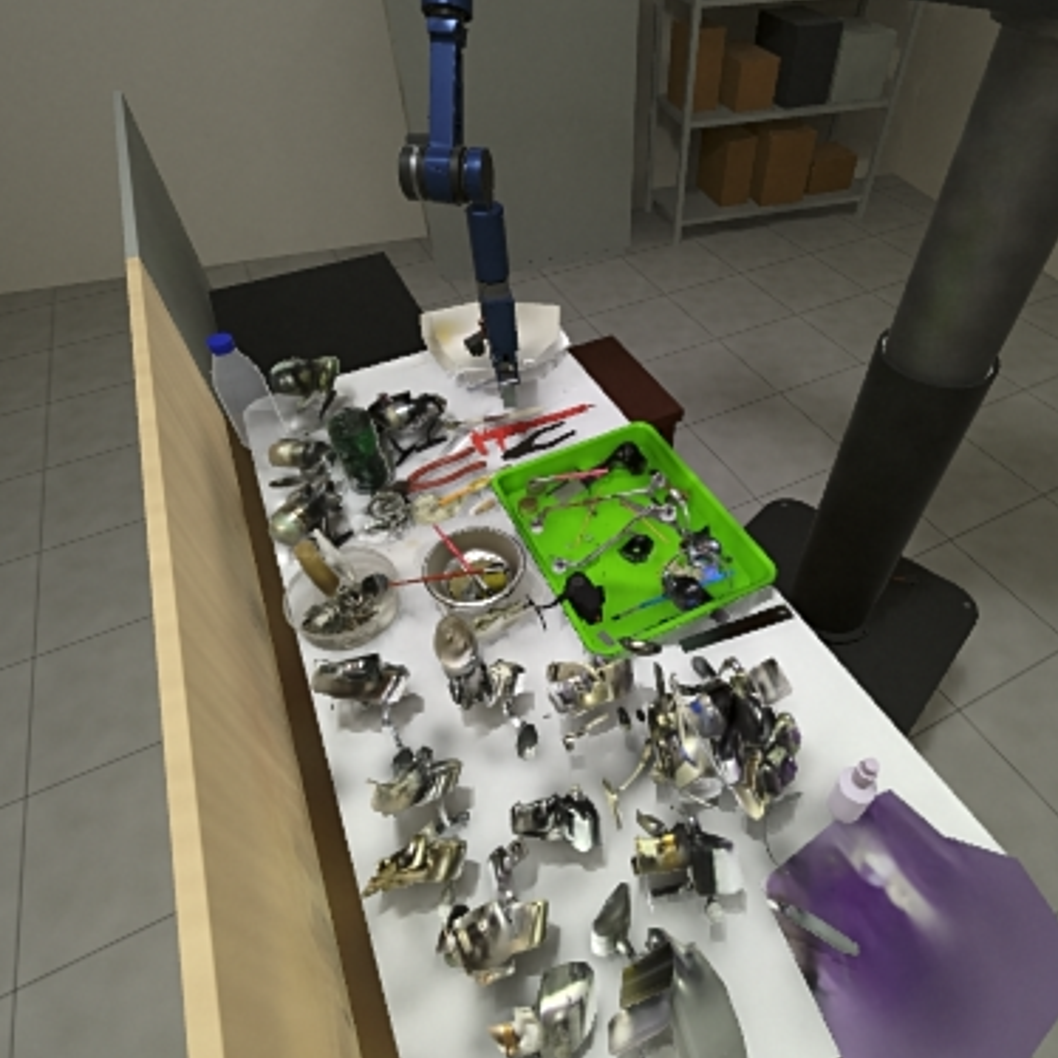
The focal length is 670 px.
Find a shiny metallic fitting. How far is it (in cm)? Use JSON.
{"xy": [779, 773], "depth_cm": 65.3}
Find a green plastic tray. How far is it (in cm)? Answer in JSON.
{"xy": [612, 572], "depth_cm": 95.4}
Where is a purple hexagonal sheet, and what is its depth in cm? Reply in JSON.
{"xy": [977, 1000], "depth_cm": 61.9}
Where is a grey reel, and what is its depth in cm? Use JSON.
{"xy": [332, 677], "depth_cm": 72.6}
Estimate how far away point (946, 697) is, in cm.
162.7
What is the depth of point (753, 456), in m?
2.21
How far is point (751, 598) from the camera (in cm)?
92.5
